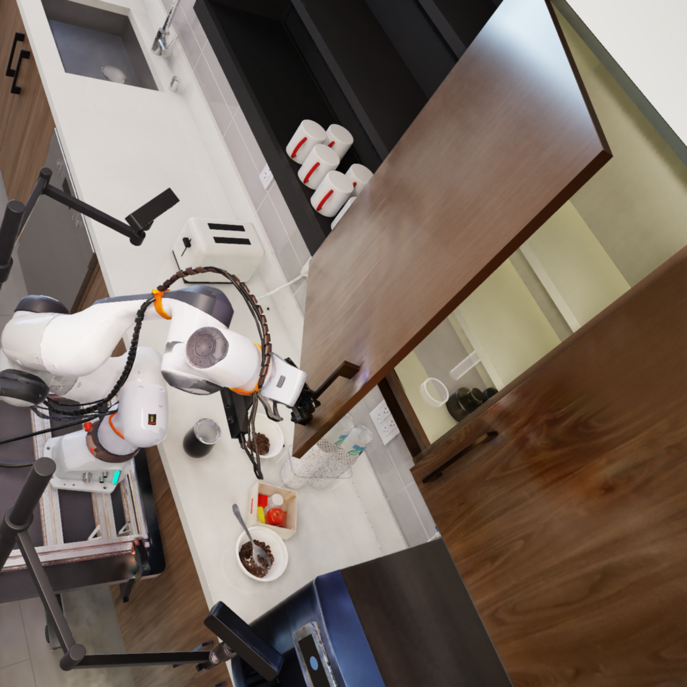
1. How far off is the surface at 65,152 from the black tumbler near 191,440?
1.24 meters
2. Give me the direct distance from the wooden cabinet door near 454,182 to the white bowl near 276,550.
1.19 meters
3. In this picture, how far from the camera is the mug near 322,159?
1.87 meters
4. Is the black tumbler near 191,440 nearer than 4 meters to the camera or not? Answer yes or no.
yes
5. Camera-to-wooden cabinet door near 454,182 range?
1.22 meters
